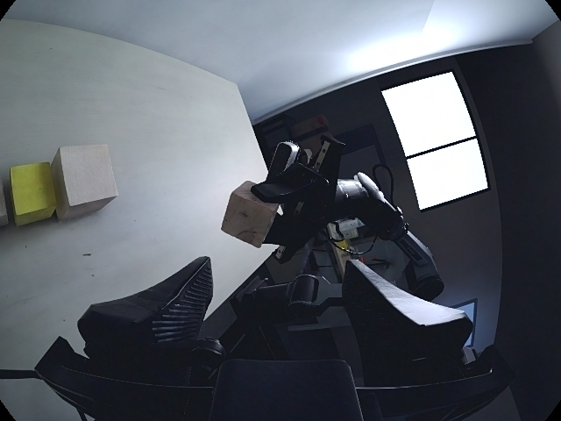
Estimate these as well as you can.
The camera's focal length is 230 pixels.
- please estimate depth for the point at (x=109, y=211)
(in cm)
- 31.7 cm
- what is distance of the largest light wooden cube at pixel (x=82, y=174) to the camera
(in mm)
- 221 mm
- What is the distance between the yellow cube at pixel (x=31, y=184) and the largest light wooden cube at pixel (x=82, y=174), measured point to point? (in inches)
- 3.0 in
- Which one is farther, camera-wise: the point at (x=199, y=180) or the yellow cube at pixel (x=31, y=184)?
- the point at (x=199, y=180)
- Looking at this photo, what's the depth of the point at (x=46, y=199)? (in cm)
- 18.0 cm
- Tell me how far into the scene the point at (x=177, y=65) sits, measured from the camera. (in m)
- 0.563 m
